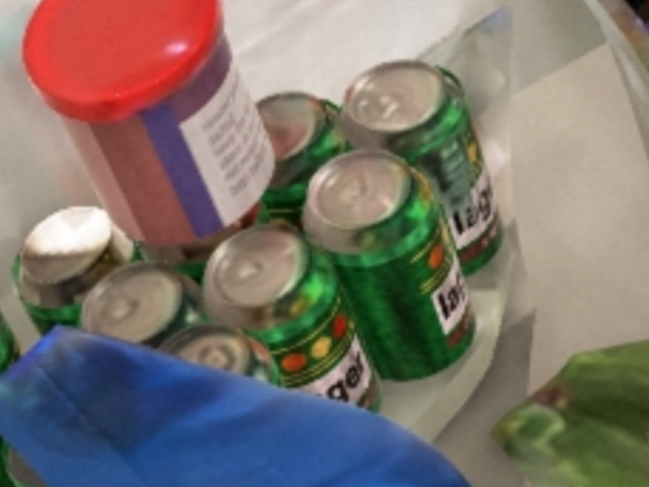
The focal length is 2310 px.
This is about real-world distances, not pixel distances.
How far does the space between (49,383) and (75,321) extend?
0.594 feet

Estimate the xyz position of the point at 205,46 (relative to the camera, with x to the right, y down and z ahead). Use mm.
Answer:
(-55, -91, 1072)

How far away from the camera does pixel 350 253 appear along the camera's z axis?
1.13 metres

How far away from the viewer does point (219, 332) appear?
1101 millimetres

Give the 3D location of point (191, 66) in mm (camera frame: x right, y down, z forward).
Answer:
(-62, -82, 1068)

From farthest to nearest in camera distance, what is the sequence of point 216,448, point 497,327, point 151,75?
point 497,327 > point 151,75 > point 216,448

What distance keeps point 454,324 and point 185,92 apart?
0.20 meters

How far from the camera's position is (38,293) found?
45.65 inches

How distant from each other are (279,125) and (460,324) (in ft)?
0.45

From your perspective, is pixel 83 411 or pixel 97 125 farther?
pixel 97 125

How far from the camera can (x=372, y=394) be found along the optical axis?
117.2 cm

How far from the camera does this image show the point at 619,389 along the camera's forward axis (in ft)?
3.91

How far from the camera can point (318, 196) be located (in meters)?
1.15

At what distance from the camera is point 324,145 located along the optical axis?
46.09 inches

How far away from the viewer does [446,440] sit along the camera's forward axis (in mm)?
1194

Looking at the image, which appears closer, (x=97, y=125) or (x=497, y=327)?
(x=97, y=125)

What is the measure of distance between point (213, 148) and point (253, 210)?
0.206 feet
